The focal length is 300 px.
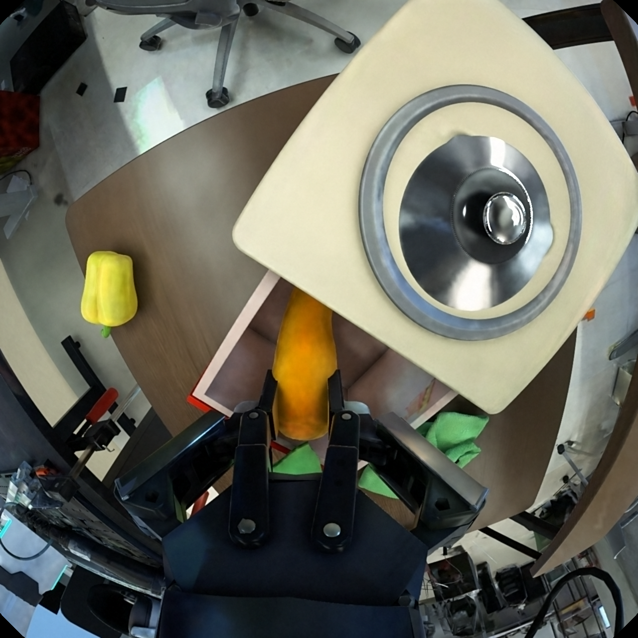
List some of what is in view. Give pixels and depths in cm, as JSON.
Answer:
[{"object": "silver pot lid", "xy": [483, 260], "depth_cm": 9.5}, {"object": "grey chair", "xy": [179, 14], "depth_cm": 30.8}, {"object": "yellow bell pepper", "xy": [114, 294], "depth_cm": 19.0}]

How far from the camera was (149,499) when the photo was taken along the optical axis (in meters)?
0.081

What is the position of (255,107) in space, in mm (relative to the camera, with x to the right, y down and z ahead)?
(-44, -148, 170)

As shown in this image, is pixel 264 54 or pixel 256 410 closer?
pixel 256 410

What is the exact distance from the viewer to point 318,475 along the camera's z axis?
99 mm

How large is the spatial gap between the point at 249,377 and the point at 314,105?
159 mm

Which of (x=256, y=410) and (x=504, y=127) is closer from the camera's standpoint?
(x=504, y=127)

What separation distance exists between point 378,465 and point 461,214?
11.0 centimetres

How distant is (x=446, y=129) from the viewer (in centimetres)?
8.0

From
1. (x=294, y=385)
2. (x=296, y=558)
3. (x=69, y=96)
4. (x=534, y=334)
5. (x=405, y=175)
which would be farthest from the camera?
(x=69, y=96)

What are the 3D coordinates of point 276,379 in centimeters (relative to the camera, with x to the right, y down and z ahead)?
(-2.3, 3.2, 15.5)

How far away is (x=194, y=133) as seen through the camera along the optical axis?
0.579 feet

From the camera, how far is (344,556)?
67 millimetres

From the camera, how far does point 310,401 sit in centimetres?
14.8

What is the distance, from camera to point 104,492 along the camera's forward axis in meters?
0.257

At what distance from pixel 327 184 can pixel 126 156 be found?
3.599ft

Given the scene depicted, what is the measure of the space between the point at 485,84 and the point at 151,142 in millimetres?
1061

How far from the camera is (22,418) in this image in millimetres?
207
